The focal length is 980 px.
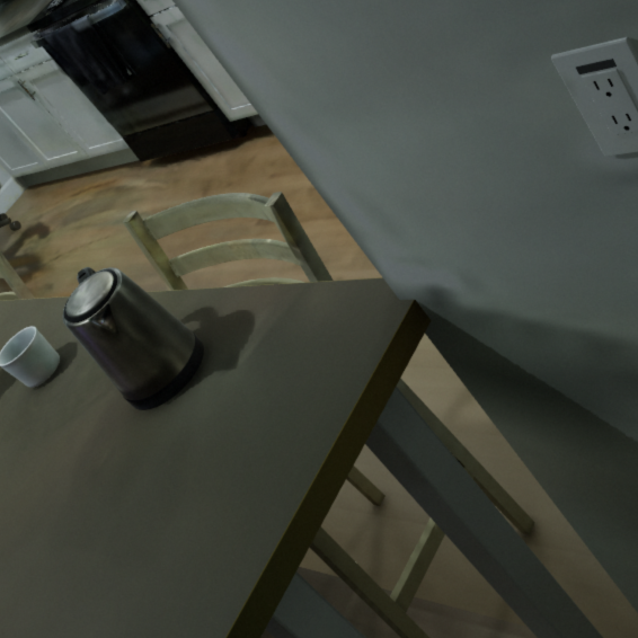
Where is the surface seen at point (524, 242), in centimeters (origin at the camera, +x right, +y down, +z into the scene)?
(21.8, -8.1, 104.5)

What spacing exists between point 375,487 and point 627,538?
0.95 metres

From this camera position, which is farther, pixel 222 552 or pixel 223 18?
pixel 222 552

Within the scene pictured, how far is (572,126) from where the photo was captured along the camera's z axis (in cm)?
88.5

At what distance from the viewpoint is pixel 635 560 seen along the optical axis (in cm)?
150.8

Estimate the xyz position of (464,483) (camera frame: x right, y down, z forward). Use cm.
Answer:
(20.0, 22.5, 136.1)

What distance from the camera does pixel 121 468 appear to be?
1359mm

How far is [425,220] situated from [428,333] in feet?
0.74

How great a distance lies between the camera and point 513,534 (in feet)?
4.71

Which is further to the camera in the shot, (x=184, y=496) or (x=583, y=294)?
(x=184, y=496)

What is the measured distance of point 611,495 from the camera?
1.38 metres

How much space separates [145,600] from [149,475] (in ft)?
0.69

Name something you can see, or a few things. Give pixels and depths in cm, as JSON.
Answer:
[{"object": "electric kettle", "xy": [102, 319], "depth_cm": 131.6}, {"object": "chair", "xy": [156, 256], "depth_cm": 192.3}, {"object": "white cup", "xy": [35, 363], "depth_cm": 166.7}]

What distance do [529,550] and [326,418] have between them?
47.5 centimetres

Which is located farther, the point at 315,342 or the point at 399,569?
the point at 399,569

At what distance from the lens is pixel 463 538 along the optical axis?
1.40 meters

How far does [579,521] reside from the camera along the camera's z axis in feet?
4.90

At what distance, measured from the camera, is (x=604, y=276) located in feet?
3.37
